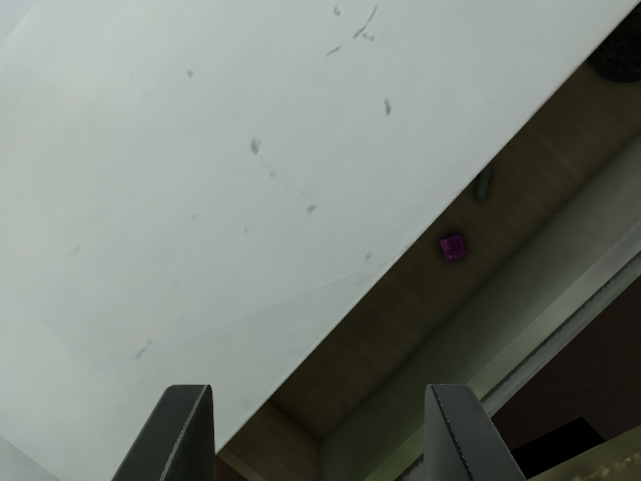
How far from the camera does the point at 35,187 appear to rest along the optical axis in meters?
0.295

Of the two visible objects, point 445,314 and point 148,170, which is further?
point 445,314

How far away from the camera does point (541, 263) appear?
0.484 metres

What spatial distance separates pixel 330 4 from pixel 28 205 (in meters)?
0.194

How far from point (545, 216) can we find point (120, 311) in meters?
0.411

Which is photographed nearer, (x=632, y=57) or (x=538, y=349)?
(x=538, y=349)

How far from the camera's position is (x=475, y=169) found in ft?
0.961

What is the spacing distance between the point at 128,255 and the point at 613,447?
377 mm

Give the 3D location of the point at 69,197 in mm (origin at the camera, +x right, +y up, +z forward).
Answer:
(-137, 23, 296)

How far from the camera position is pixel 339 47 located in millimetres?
281

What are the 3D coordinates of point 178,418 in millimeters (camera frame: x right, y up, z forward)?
(-19, -23, 71)

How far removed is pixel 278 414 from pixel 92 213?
344 mm

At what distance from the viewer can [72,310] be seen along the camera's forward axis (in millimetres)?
308

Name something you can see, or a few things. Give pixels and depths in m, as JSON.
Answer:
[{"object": "small purple block", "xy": [452, 243], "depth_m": 0.533}, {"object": "dark grey pen", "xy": [481, 187], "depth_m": 0.524}]

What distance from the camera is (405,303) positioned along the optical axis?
55.4 cm

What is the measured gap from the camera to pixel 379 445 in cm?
47.5

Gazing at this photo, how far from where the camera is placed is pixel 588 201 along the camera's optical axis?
19.65 inches

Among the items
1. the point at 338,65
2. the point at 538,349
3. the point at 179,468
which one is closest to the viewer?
the point at 179,468
